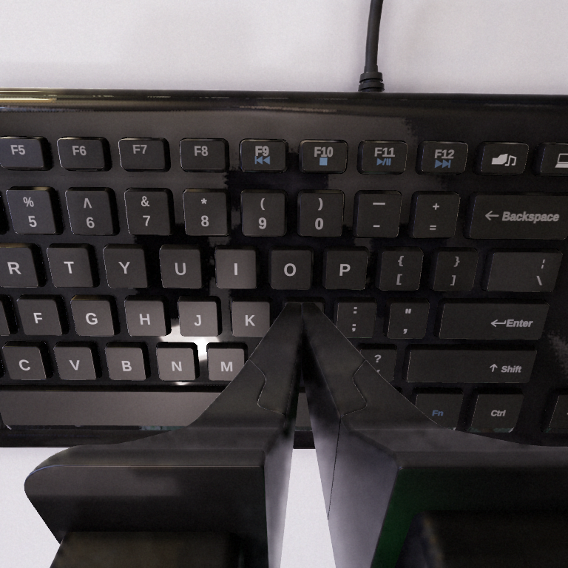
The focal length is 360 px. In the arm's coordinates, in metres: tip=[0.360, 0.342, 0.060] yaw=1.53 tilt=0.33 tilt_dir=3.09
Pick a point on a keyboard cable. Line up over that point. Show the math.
Keyboard cable: pixel (369, 47)
Going straight down, the gripper lands at: (297, 305)
Offset right in the picture ≈ 0.023 m
Offset up in the picture ≈ 0.085 m
Picture right, in the arm's axes = (cos(yaw), sin(yaw)) = (cos(1.53), sin(1.53)) = (0.041, 0.999)
Picture up, in the arm's axes = (-sin(yaw), cos(yaw)) = (-0.999, 0.041)
Move = offset right · picture right + offset up · picture up = 0.023 · (0.041, 0.999) + 0.085 · (-0.999, 0.041) = (-0.084, 0.026) m
Target = tip + move = (0.360, 0.342) + (-0.084, 0.026) = (0.276, 0.368) m
Length of the move = √((-0.084)² + 0.026²) = 0.088 m
Lined up before the move (within 0.02 m)? 0.088 ≥ 0.02, so no
